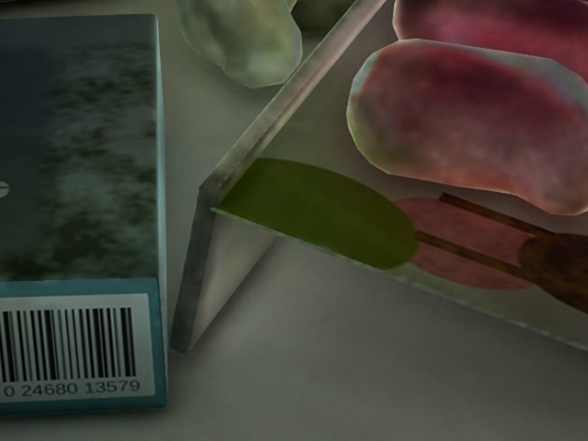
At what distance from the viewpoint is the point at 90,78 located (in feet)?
1.626

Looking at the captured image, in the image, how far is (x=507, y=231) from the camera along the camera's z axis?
0.453 m

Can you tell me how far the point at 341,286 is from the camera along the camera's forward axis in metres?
0.480

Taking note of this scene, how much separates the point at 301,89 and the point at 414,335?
48 millimetres

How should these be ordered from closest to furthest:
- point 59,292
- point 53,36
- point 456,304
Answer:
point 59,292 → point 456,304 → point 53,36

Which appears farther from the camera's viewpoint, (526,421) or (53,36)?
(53,36)

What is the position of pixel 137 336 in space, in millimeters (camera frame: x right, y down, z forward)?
(-26, 19, 439)

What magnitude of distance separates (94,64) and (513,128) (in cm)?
9.2

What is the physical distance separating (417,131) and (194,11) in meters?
0.108

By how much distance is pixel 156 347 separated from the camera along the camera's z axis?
440 millimetres

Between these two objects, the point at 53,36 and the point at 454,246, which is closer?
the point at 454,246

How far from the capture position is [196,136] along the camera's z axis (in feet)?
1.747

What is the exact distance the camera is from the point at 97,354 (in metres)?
0.441

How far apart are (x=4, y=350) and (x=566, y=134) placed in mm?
99

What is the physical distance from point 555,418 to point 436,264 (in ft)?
0.105

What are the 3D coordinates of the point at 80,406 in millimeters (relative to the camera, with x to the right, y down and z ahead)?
(-35, 31, 446)

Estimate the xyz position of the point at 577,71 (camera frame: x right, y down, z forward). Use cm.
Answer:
(5.0, -2.6, 47.0)

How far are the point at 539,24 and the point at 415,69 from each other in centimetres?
3.6

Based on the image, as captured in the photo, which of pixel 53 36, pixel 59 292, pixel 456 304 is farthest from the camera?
pixel 53 36

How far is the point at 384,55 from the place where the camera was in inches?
17.75

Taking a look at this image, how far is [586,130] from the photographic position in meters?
0.445

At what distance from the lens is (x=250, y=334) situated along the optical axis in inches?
18.40
